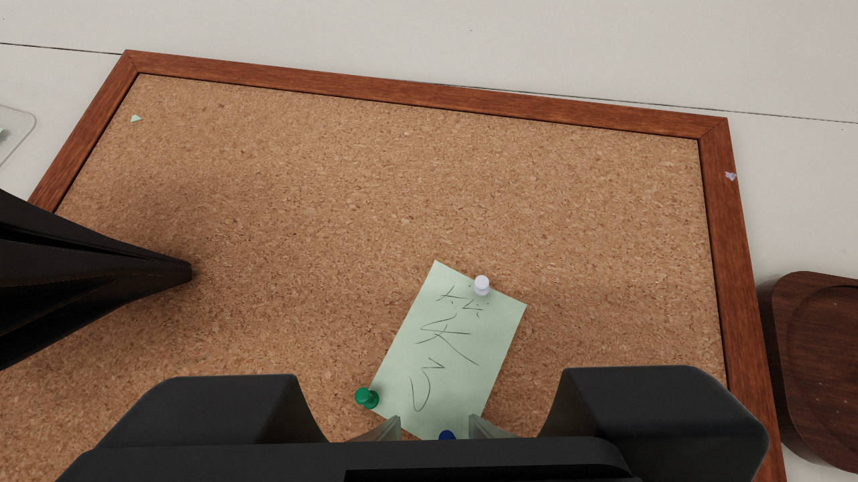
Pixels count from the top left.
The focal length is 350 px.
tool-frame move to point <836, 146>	Right: 26 centimeters, then up: 10 centimeters, then forward: 12 centimeters.
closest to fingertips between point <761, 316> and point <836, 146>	Point <761, 316>.
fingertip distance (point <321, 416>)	5 centimeters.
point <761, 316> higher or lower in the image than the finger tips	Higher.
